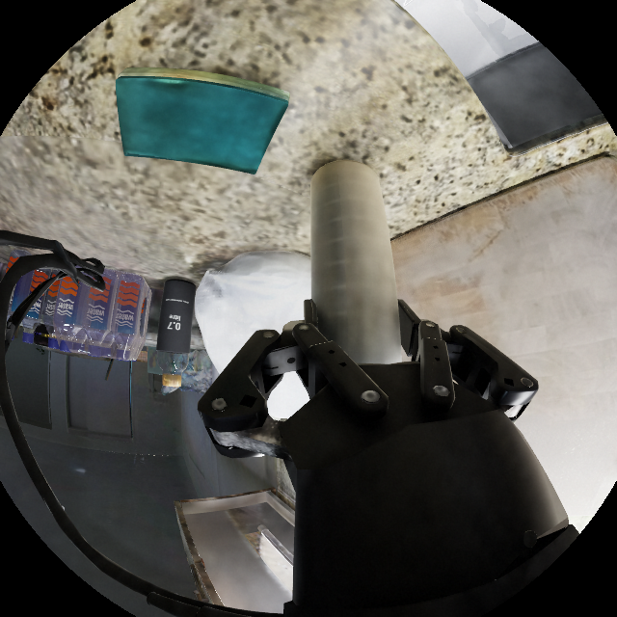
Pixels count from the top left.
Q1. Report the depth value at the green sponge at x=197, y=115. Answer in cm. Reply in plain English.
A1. The range from the camera to the green sponge at x=197, y=115 is 11.0 centimetres.

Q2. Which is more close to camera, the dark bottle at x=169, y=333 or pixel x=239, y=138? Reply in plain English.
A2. For the dark bottle at x=169, y=333 versus pixel x=239, y=138, closer to the camera is pixel x=239, y=138.

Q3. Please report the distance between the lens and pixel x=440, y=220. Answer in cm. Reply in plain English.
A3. The camera sees pixel x=440, y=220 at a depth of 24.1 centimetres.

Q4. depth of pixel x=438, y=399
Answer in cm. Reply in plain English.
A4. In this image, the depth of pixel x=438, y=399 is roughly 6.6 centimetres.

